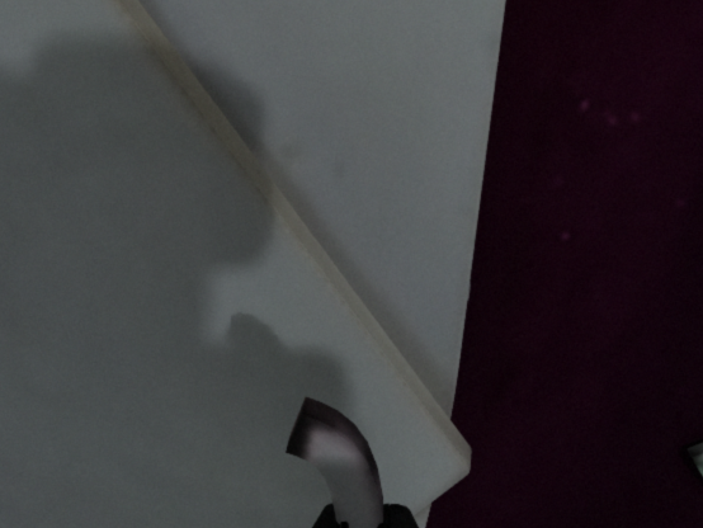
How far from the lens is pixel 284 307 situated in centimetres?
13.4

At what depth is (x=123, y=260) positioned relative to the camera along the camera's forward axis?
0.139 metres

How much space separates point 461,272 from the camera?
0.144 m

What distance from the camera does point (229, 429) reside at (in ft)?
0.494

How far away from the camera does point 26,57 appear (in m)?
0.126

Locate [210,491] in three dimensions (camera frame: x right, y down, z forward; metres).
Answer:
(-0.038, 0.061, 0.160)

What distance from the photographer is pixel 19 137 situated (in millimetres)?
133

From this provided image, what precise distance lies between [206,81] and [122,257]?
0.156ft

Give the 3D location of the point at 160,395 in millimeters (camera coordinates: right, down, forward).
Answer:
(-48, 33, 151)

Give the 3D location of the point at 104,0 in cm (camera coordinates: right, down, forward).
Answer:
(-4.9, -5.3, 11.7)

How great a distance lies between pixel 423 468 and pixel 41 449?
0.346 feet

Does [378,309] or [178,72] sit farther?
[378,309]

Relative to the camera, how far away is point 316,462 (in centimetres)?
8.2

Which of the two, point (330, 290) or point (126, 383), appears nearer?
point (330, 290)

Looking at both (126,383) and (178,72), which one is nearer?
(178,72)

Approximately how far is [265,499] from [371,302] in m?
0.059

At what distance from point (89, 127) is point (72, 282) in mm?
39

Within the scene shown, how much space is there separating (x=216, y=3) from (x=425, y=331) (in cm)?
9.7

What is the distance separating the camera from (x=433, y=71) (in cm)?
13.3

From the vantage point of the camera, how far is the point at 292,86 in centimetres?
14.1
